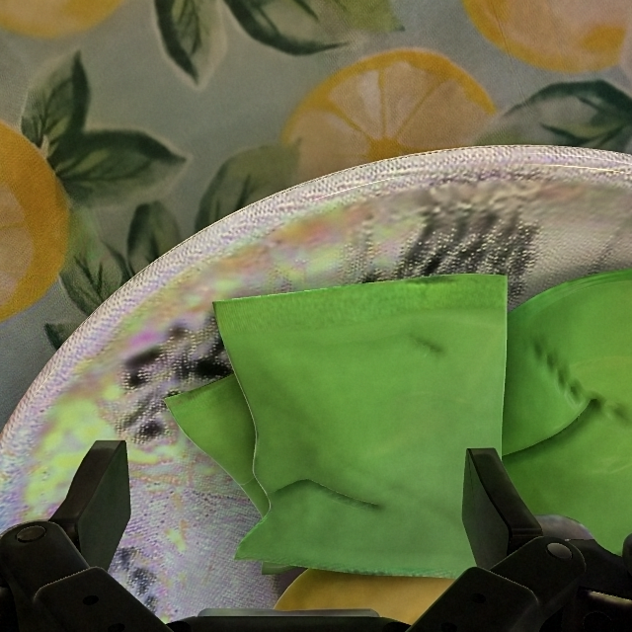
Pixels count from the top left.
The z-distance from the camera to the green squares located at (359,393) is 210 millimetres.
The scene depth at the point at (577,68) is 242 millimetres.
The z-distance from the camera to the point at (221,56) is 243 millimetres.
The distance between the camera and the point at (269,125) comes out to 248 millimetres.
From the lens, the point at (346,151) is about 250 millimetres away.
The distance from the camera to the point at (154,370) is 222 millimetres.
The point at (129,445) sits 236 millimetres from the camera.
